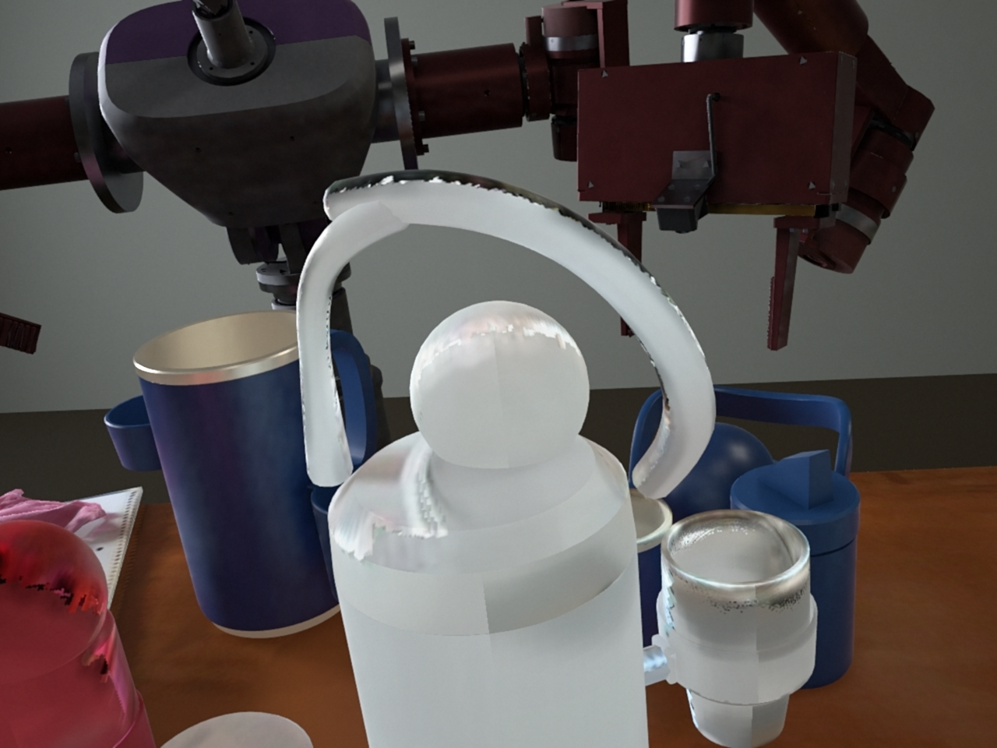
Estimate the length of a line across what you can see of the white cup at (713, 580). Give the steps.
True span ≈ 6.5 cm
Opposite edges: (662, 580), (809, 580)
Span in pixels = 809 − 662 = 147 px
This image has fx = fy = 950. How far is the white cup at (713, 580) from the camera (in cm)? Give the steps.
Distance from the camera = focal length × true span ÷ span in pixels = 950 × 6.5 ÷ 147 = 42.0 cm
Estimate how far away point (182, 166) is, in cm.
100.0
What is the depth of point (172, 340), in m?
0.678
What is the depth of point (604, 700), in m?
0.362
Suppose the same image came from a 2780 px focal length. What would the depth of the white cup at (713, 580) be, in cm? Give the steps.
Distance from the camera = focal length × true span ÷ span in pixels = 2780 × 6.5 ÷ 147 = 122.9 cm
